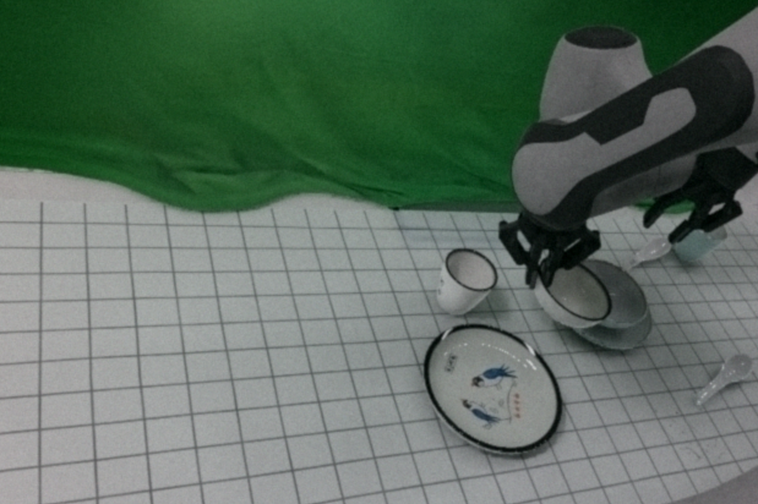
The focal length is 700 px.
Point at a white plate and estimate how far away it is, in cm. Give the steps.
Pixel: (496, 371)
Endpoints: (438, 335), (545, 442)
Size in the image = sqrt((545 - 438)^2 + (442 - 335)^2) = 151 px
Actual size: about 18.8 cm
Depth = focal length * actual size / size in the image = 700 * 18.8 / 151 = 87.2 cm
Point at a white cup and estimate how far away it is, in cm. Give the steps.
Pixel: (461, 269)
Endpoints: (438, 303), (486, 255)
Size in the image = sqrt((486 - 438)^2 + (303 - 255)^2) = 68 px
Actual size: about 9.1 cm
Depth = focal length * actual size / size in the image = 700 * 9.1 / 68 = 93.7 cm
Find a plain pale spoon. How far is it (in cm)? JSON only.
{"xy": [740, 371], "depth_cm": 108.5}
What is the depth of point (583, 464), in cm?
87.8
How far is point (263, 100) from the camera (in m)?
0.937
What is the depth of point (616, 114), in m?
0.534
